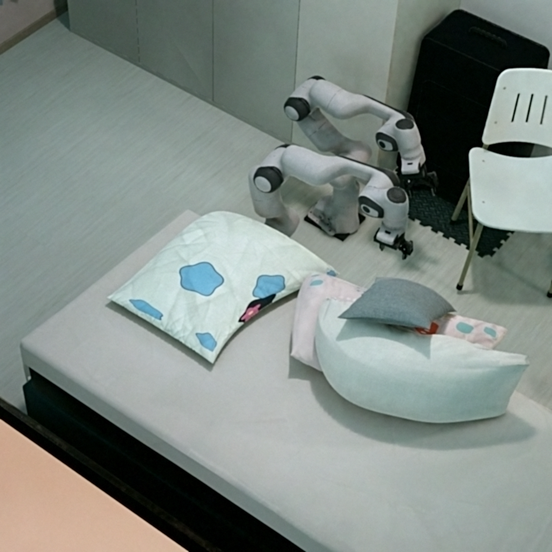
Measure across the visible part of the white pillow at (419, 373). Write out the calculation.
Physical size ≈ 65.1 cm
Opposite edges: (315, 342), (509, 400)
Size in pixels = √((509 - 315)² + (400 - 342)²) = 202 px
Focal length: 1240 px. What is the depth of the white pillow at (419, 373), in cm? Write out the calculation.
Depth = focal length × physical size / size in pixels = 1240 × 65.1 / 202 = 399.6 cm
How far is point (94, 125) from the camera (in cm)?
563.7
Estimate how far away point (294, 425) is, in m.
3.98
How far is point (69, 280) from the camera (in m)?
4.99
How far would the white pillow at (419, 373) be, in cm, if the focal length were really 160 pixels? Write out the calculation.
Depth = focal length × physical size / size in pixels = 160 × 65.1 / 202 = 51.6 cm
